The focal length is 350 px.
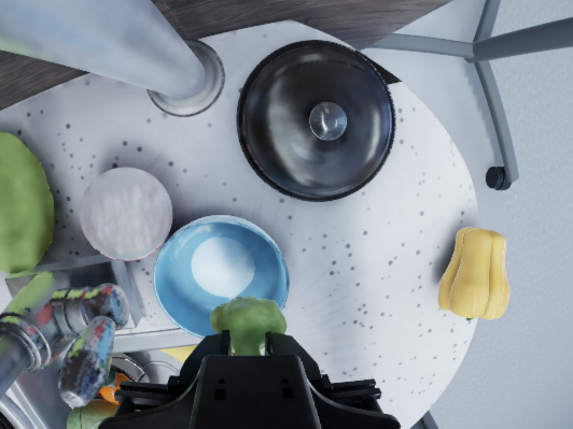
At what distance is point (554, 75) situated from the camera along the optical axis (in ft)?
2.533

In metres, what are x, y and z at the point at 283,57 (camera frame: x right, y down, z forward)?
(0.000, -0.085, 0.175)

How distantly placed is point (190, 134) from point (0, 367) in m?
0.160

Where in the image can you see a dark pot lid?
(330, 96)

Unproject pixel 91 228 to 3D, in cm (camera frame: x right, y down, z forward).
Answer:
(-9.8, 0.8, 15.6)

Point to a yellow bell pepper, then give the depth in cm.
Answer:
[470, 269], 19.3 cm

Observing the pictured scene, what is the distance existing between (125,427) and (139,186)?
0.119 metres

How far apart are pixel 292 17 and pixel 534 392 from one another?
173.9 cm

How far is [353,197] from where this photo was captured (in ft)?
0.683

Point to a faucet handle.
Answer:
(86,354)

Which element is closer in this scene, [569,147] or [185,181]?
[185,181]

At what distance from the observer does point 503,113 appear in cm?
66.8

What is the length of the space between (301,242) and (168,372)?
0.685 ft

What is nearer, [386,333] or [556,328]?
[386,333]

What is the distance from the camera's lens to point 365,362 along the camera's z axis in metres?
0.245

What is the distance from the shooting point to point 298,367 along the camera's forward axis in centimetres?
8.7

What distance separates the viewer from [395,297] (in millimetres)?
232

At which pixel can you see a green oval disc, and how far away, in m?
[22,225], 0.185 m

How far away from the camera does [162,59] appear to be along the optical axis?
87mm

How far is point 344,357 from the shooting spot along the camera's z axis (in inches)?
9.48

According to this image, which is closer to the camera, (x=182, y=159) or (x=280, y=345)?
(x=280, y=345)
